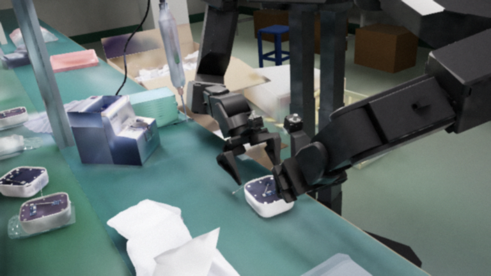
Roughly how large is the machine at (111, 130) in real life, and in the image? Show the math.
Physical size ≈ 22.9 cm
Endpoints: (72, 130), (157, 130)
Size in pixels = 157 − 72 = 85 px
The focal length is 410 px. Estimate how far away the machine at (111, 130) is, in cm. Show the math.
Depth = focal length × physical size ÷ size in pixels = 410 × 22.9 ÷ 85 = 110.5 cm
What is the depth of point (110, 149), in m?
1.102
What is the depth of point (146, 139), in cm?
111.6
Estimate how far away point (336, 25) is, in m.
1.023
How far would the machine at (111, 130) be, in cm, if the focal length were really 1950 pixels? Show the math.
Depth = focal length × physical size ÷ size in pixels = 1950 × 22.9 ÷ 85 = 525.4 cm
